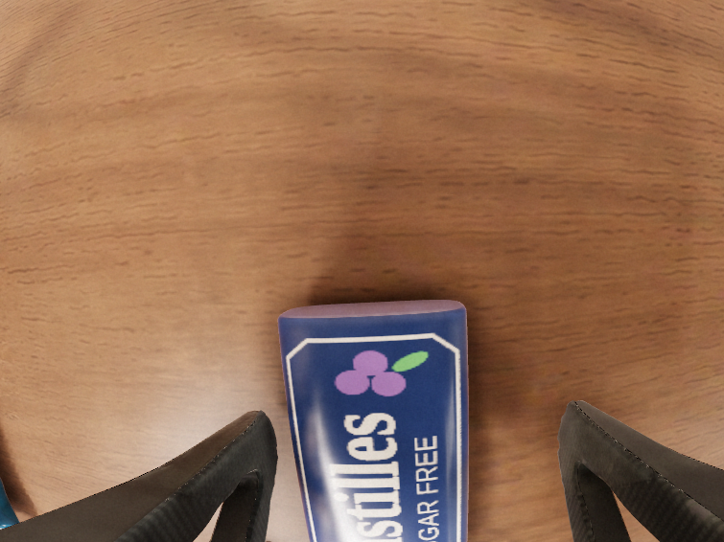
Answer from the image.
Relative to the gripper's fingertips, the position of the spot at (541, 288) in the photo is higher.
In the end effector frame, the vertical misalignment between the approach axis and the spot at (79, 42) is 0.103 meters up.
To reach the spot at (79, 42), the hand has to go left.
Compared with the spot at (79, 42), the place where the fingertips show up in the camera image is lower.
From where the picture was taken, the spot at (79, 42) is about 0.102 meters away.
